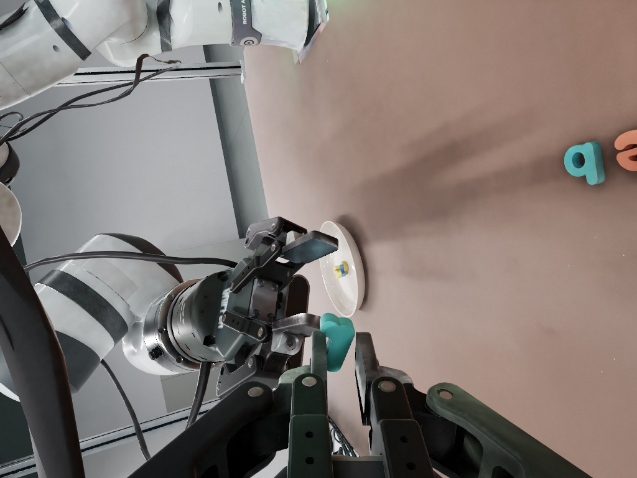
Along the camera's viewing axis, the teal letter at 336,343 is 18.3 cm out.
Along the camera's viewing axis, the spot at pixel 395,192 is 57.9 cm out.
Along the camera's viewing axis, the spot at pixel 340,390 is 101.6 cm out.
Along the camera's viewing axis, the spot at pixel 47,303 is 35.6 cm out.
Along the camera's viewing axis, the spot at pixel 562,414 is 37.1 cm out.
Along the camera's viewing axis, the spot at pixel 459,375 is 51.5 cm out.
